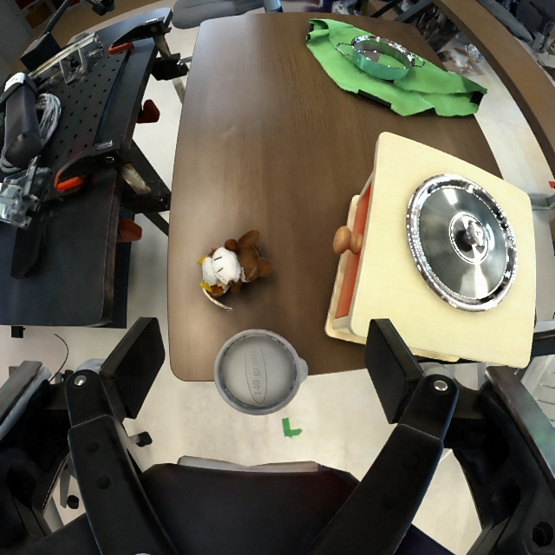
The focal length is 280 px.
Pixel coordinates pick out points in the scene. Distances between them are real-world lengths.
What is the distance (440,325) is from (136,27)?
0.518 meters

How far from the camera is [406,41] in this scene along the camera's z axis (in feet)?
1.163

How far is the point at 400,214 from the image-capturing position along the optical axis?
161mm

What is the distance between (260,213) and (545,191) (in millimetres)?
1824

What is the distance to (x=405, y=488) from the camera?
0.034 metres

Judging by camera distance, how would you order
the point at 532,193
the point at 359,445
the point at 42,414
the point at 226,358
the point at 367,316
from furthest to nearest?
1. the point at 532,193
2. the point at 359,445
3. the point at 226,358
4. the point at 367,316
5. the point at 42,414

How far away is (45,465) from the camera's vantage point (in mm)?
50

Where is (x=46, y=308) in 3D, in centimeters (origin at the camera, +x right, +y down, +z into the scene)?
(-24.3, 3.2, 22.0)

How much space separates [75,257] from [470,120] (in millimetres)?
561

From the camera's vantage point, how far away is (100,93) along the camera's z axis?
0.266 meters

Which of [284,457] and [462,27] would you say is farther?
[284,457]

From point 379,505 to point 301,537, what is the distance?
14 millimetres

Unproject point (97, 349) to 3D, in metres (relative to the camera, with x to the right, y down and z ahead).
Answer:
(-0.741, 0.298, 0.954)

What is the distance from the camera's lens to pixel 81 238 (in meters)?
0.234

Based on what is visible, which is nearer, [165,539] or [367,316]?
[165,539]

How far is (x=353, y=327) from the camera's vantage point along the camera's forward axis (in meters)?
0.148

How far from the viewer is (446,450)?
2.338ft
